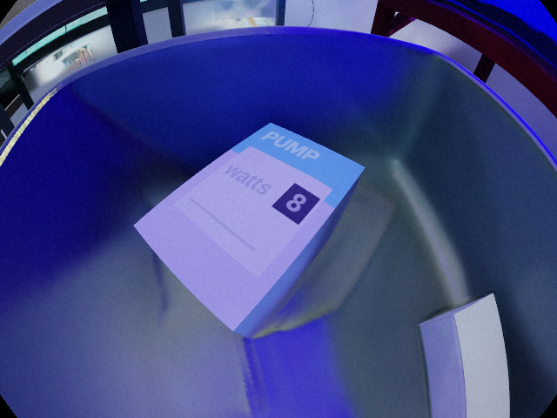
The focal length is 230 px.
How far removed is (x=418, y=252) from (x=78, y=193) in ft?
1.096

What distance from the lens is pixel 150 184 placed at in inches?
8.14

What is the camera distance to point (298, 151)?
6.03 inches

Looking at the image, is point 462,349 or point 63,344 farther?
point 462,349

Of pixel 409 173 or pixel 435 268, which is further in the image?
pixel 409 173

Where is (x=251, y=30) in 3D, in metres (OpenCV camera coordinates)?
(-0.020, -0.129, 0.132)

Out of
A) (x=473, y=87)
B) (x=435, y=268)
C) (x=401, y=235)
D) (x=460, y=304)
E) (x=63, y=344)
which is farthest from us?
(x=401, y=235)

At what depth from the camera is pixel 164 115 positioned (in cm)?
16.3

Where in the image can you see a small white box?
(471, 330)

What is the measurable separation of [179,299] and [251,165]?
14.3cm

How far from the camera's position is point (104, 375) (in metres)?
0.095

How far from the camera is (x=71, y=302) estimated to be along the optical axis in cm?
9.6

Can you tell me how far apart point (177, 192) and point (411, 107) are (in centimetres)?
24.3

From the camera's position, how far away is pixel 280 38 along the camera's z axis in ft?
0.461

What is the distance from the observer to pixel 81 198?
0.431 ft

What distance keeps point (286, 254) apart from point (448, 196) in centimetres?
19.1

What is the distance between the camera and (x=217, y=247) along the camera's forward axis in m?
0.112

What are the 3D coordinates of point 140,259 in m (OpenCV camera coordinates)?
(-0.138, 0.051, 0.199)
